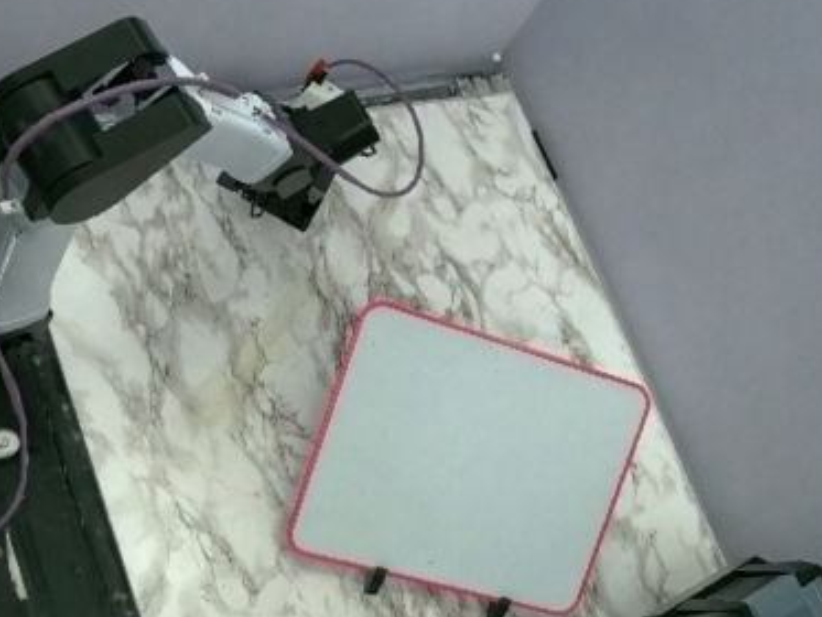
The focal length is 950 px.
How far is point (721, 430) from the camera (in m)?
1.204
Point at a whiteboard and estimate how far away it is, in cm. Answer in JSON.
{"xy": [439, 415], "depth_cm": 100.4}
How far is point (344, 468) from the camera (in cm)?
98.7
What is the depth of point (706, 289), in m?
1.170
